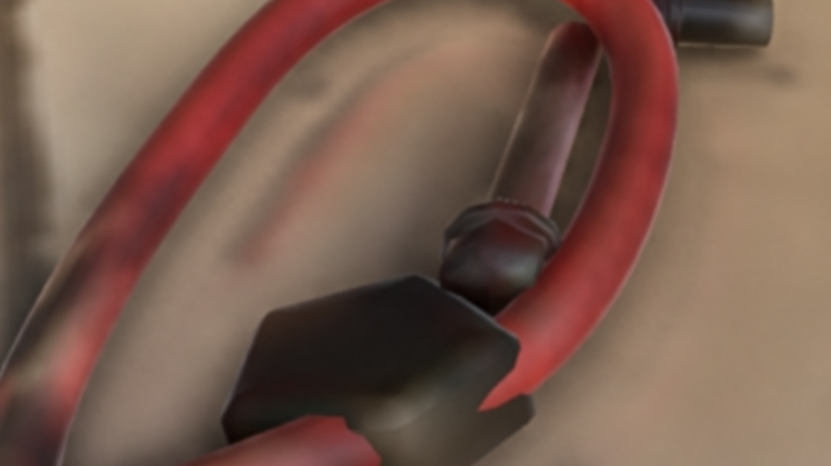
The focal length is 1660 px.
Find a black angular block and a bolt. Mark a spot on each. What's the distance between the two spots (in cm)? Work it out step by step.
Black angular block: at (384, 368), depth ≈ 13.7 cm
Bolt: at (477, 251), depth ≈ 14.5 cm
Difference across the image ≈ 1.2 cm
Depth difference = 14.5 − 13.7 = 0.8 cm
Straight-line distance = √(difference across the image² + depth difference²) = √(1.2² + 0.8²) = 1.4 cm
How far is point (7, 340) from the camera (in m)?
0.153
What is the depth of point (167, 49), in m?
0.188
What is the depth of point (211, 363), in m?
0.152
